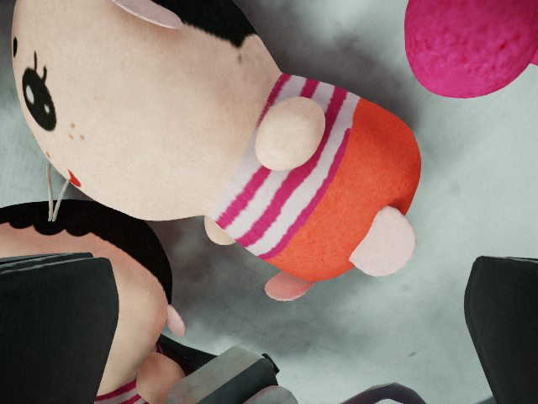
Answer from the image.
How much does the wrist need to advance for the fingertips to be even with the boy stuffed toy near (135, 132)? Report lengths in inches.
4 inches
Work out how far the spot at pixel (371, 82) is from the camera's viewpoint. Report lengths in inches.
9 inches
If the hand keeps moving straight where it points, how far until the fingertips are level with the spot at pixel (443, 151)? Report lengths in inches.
6 inches
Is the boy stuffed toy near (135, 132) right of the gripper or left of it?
left
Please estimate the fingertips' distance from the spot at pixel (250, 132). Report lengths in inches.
5 inches
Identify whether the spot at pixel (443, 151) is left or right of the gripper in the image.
right
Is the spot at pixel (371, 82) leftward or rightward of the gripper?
right
